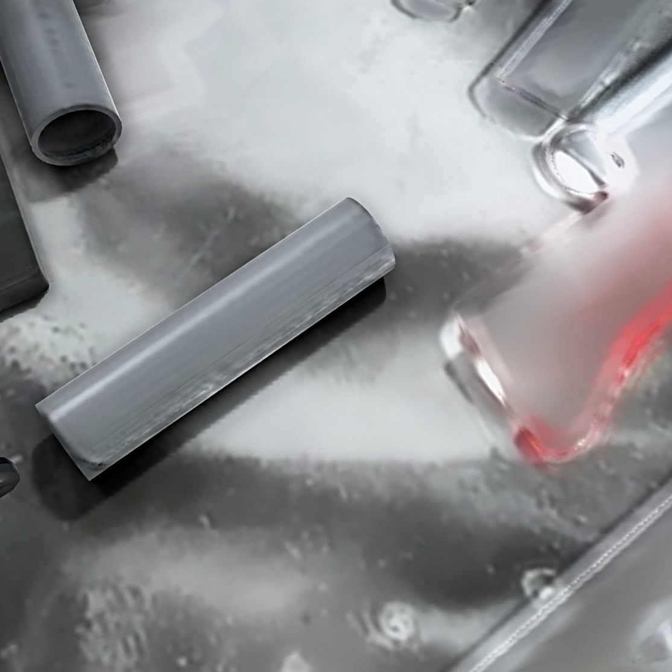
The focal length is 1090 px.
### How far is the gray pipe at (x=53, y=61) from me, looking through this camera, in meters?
~0.286 m

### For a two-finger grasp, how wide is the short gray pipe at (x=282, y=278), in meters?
~0.022 m

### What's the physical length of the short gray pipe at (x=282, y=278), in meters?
~0.091 m

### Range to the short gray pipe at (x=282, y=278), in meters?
~0.263 m

